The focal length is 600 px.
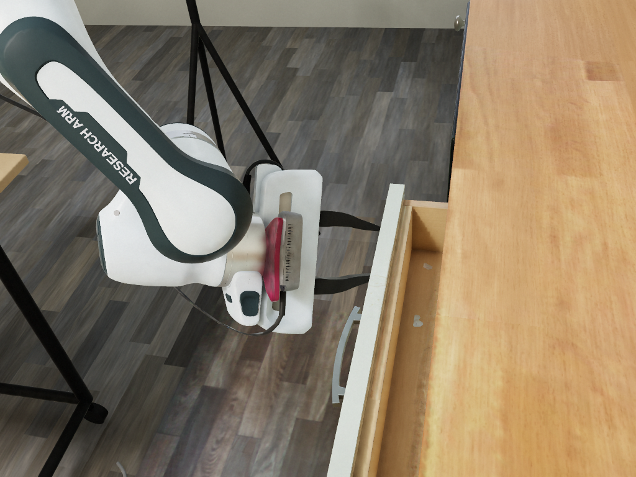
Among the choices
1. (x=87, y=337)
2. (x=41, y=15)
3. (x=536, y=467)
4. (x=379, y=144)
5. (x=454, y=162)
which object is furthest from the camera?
(x=379, y=144)

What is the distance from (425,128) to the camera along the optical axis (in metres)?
2.375

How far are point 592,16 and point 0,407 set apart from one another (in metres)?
1.622

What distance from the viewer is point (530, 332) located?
0.499m

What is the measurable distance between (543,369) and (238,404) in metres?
1.165

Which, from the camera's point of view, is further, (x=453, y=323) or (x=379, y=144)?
(x=379, y=144)

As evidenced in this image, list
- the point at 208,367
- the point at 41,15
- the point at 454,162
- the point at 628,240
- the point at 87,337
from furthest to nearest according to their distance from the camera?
1. the point at 87,337
2. the point at 208,367
3. the point at 454,162
4. the point at 628,240
5. the point at 41,15

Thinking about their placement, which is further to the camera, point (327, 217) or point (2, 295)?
point (2, 295)

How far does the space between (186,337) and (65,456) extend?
0.422 meters

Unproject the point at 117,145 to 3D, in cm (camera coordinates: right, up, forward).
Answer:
(-16.7, 7.8, 50.2)

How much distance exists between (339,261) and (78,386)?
0.826 metres

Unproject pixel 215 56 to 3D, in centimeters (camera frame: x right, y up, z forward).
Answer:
(-27.1, 48.4, 159.8)

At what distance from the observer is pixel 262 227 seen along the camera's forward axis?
27.18 inches

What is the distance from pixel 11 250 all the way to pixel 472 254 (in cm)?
189.9

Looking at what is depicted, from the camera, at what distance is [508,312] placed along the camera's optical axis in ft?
1.697

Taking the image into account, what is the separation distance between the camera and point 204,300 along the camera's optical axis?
5.913 ft

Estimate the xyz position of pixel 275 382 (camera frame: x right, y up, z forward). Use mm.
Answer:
(-111, -375, 1565)

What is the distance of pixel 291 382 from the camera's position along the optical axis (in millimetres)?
1562

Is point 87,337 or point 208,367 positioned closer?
point 208,367

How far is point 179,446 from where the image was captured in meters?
1.455

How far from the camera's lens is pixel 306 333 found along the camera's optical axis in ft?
5.501

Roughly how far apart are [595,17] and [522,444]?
2.444 ft

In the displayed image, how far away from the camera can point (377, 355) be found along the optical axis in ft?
1.989
